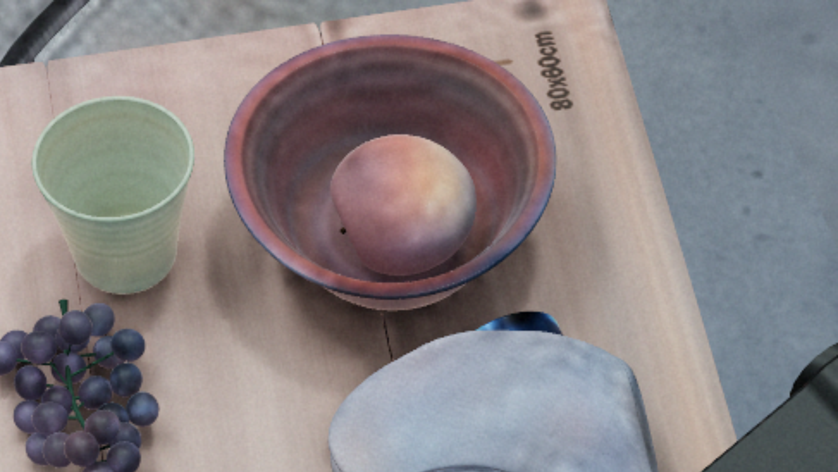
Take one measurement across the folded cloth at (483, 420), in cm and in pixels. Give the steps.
Actual size ≈ 15.1 cm
Edge pixels: (348, 396), (655, 452)
Apparent size = sqrt((655 - 348)^2 + (452 - 396)^2) = 312 px
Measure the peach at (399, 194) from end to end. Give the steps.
Actual size ≈ 7.0 cm
Edge pixels: (365, 143), (444, 261)
Apparent size = sqrt((444 - 365)^2 + (261 - 143)^2) = 142 px
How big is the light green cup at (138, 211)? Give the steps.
Actual size ≈ 9.5 cm
Edge pixels: (85, 101), (168, 272)
Apparent size = sqrt((168 - 85)^2 + (272 - 101)^2) = 190 px
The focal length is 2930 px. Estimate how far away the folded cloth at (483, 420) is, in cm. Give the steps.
Depth = focal length * actual size / apparent size = 2930 * 15.1 / 312 = 141.8 cm
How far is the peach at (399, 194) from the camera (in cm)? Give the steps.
Depth = focal length * actual size / apparent size = 2930 * 7.0 / 142 = 144.4 cm
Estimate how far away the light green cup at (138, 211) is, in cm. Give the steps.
Depth = focal length * actual size / apparent size = 2930 * 9.5 / 190 = 146.5 cm
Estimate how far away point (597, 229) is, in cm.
149.2
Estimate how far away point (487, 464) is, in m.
1.35
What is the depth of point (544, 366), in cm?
136.3
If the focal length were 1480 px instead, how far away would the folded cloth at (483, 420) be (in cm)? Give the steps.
Depth = focal length * actual size / apparent size = 1480 * 15.1 / 312 = 71.6 cm
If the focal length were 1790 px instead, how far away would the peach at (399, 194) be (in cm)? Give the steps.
Depth = focal length * actual size / apparent size = 1790 * 7.0 / 142 = 88.2 cm
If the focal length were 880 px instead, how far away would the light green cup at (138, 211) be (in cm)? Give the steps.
Depth = focal length * actual size / apparent size = 880 * 9.5 / 190 = 44.0 cm
